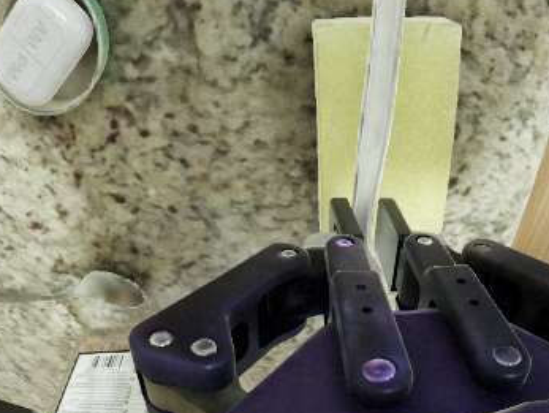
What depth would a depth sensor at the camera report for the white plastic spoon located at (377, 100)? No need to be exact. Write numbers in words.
Six inches

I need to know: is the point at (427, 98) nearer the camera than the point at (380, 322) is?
Nope

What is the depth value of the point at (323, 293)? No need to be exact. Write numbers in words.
Five inches

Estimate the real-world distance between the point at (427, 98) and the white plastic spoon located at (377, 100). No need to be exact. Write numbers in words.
Two inches

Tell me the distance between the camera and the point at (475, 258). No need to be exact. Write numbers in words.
Five inches

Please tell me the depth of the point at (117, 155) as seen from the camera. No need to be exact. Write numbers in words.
Nine inches

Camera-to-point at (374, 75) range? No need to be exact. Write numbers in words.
Five inches

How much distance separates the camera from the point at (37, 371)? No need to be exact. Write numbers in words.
Fourteen inches

